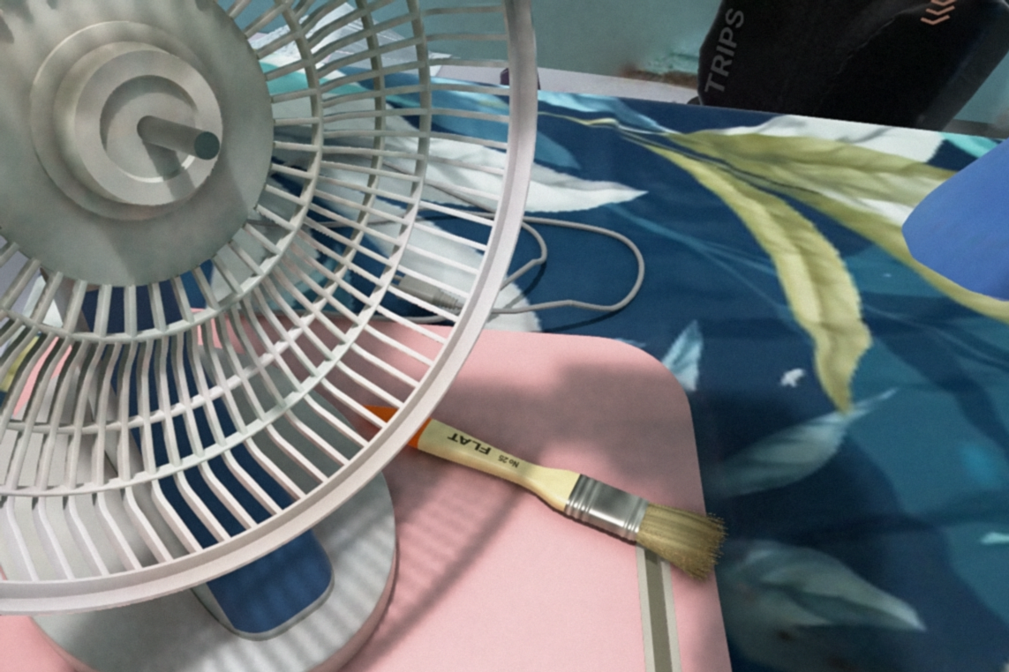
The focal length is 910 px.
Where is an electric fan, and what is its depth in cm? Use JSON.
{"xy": [129, 481], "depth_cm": 31.4}
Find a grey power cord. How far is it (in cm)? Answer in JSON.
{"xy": [609, 232], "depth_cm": 72.5}
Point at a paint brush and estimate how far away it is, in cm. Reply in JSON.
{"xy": [670, 525], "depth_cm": 50.0}
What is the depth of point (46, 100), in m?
0.261
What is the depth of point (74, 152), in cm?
26.3
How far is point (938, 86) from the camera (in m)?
1.163
